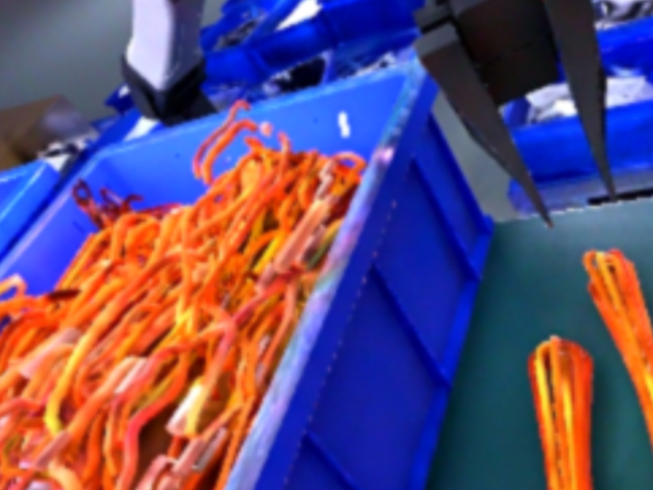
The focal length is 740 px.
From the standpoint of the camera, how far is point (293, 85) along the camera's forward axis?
7.001ft

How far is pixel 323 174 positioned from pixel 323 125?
0.135 m

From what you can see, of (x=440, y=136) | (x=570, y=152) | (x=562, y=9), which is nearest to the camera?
(x=562, y=9)

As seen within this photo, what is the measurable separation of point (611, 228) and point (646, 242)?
0.031 meters

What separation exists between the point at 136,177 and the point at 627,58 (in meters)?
1.225

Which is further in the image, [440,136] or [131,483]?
[440,136]

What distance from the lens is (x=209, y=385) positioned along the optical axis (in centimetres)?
33.4

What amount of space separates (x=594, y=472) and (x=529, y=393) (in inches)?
2.64

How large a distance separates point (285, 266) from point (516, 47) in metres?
0.159

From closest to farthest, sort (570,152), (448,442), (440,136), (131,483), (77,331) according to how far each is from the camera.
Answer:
(131,483) < (77,331) < (448,442) < (440,136) < (570,152)

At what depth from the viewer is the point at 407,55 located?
225.4cm

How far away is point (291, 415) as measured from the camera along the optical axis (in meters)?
0.314

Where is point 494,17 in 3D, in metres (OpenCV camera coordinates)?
(0.079, -0.107, 0.336)

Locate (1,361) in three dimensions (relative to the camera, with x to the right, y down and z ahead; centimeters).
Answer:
(-16.6, 6.0, 41.5)

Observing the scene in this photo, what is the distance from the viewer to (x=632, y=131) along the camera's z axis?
1.366 metres

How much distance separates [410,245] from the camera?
445mm

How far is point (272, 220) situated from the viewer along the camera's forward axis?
1.445 ft

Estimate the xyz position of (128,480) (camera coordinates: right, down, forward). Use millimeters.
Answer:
(-80, 97, 323)

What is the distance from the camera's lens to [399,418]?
1.368ft

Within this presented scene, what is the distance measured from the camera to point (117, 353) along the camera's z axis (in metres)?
0.382

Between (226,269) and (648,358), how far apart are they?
22.9cm

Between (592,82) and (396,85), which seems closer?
(592,82)

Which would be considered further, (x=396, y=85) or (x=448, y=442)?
(x=396, y=85)
